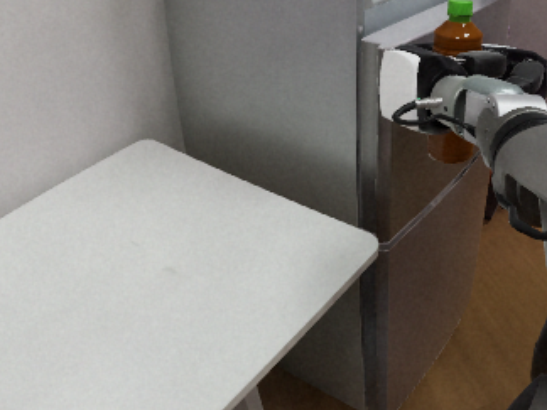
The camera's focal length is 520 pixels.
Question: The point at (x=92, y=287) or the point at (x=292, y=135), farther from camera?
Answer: point at (x=292, y=135)

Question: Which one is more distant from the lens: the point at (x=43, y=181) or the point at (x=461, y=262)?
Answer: point at (x=461, y=262)

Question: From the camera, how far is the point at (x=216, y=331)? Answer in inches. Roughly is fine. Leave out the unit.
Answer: 26

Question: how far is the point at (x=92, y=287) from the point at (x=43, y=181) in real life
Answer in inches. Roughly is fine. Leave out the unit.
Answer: 13

